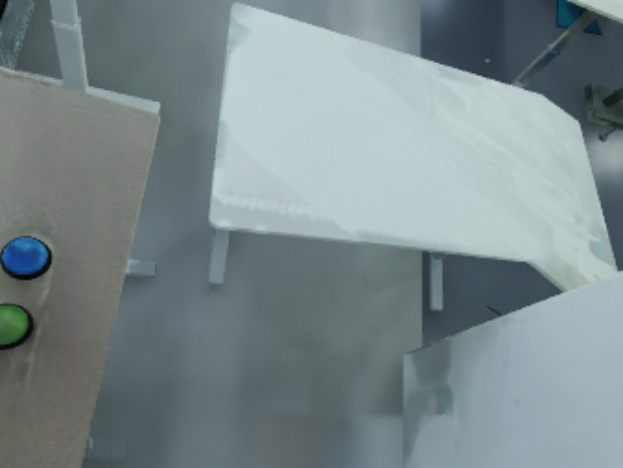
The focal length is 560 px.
- the point at (183, 135)-the point at (351, 32) closer to camera: point at (183, 135)
- the point at (279, 334)-the point at (327, 15) closer to camera: point at (279, 334)
- depth to the point at (152, 222) (metres): 2.2
- line length the point at (327, 15) to the point at (214, 321) (metres): 1.6
- the point at (282, 290) range from camera (metres): 2.2
- range to the point at (214, 321) (metres): 2.1
- straight-line distance the point at (152, 222) to the point at (183, 135) (metres): 0.4
- direct distance the point at (351, 32)–the point at (279, 334) (metres): 1.5
